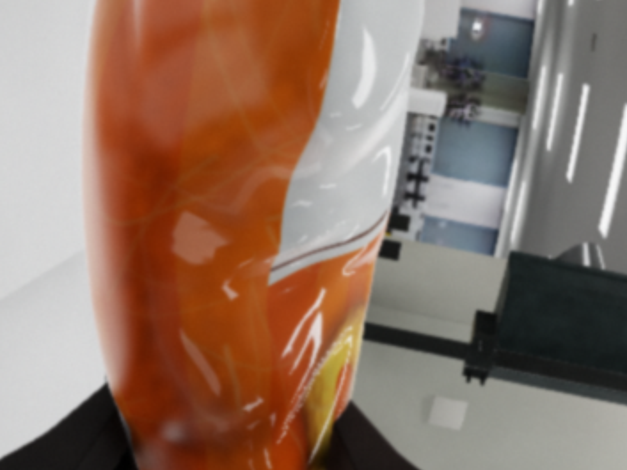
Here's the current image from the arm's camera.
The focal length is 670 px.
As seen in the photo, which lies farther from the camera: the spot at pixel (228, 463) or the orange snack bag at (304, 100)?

spot at pixel (228, 463)

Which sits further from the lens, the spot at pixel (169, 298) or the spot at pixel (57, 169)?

spot at pixel (57, 169)

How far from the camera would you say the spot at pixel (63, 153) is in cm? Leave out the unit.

41.4

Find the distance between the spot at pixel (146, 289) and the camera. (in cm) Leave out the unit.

5.8

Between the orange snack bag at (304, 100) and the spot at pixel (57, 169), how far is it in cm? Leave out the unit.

40.9

